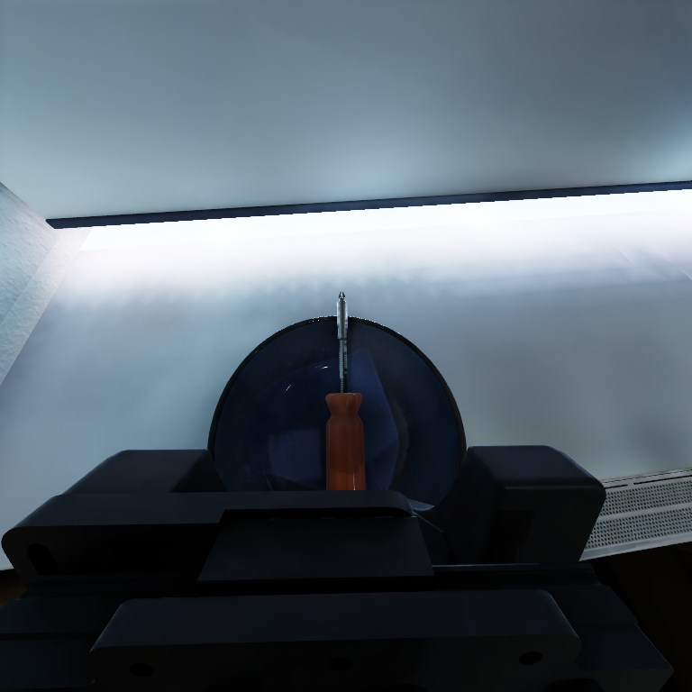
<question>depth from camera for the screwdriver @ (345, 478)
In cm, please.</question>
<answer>17.2 cm</answer>
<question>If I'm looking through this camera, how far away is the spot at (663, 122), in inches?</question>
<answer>11.4 in</answer>
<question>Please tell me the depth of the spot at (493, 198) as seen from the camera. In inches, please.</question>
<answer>13.5 in</answer>
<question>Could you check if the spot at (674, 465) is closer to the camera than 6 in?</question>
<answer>no</answer>
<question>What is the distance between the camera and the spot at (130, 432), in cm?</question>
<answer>23.0 cm</answer>
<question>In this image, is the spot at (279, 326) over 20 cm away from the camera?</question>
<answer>yes</answer>
